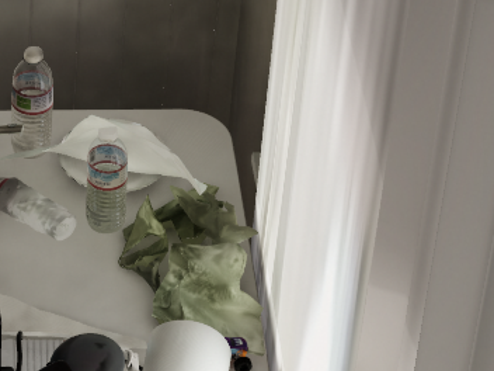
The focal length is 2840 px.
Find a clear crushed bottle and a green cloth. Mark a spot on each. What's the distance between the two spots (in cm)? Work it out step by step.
Clear crushed bottle: at (56, 217), depth ≈ 436.1 cm
Green cloth: at (218, 307), depth ≈ 425.8 cm
Difference across the image ≈ 27.5 cm
Depth difference = 436.1 − 425.8 = 10.3 cm
Straight-line distance = √(difference across the image² + depth difference²) = √(27.5² + 10.3²) = 29.4 cm
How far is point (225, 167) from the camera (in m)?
4.52
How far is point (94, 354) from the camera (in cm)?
391.3
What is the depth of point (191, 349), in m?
4.04
